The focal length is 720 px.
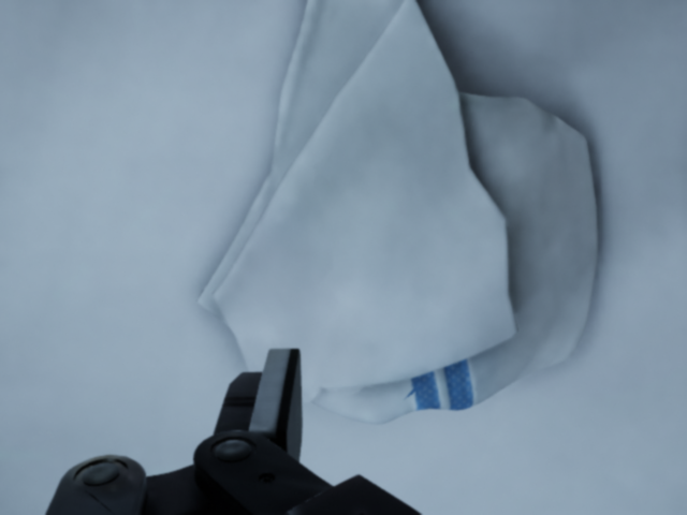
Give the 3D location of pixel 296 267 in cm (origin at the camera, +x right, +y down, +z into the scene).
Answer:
(-1.9, 0.4, 29.6)

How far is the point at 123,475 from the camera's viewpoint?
10.4 centimetres

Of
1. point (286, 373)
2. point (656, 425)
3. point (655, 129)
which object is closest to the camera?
point (286, 373)

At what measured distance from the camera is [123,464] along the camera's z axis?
0.106 meters

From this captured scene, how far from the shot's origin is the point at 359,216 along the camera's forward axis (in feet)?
0.908

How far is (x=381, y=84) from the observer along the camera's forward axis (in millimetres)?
275

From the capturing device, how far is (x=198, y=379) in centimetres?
34.7

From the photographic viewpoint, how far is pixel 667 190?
1.068 ft

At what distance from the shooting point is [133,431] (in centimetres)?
35.4

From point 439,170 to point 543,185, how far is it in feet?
0.166

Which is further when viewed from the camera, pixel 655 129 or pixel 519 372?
pixel 655 129

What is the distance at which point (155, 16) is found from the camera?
0.298 metres

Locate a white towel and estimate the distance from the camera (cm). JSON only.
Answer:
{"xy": [440, 219], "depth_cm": 25.9}

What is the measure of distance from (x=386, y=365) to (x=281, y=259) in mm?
65

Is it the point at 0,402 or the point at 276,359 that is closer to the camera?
the point at 276,359

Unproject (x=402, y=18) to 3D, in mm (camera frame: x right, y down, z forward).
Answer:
(22, -91, 273)

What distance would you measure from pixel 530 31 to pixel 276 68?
4.27 inches

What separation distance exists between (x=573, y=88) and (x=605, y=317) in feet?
0.359
